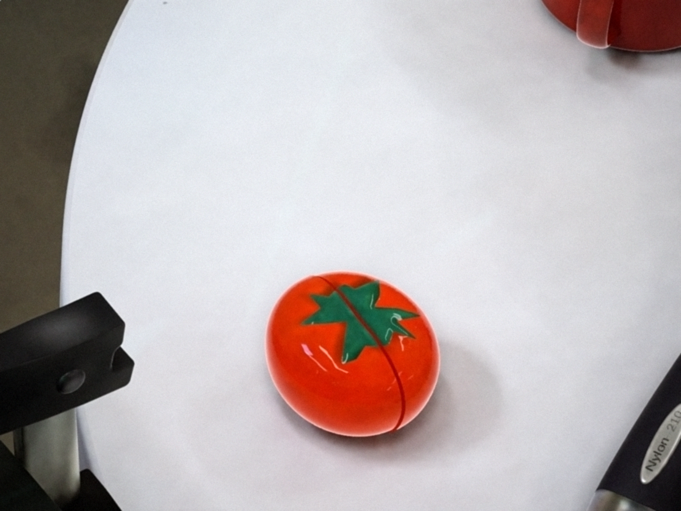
How far back from the lens is the red tomato? -> Approx. 89.6 cm.
Ignore everything else; how wide is the red tomato? -> Approx. 5.9 cm.
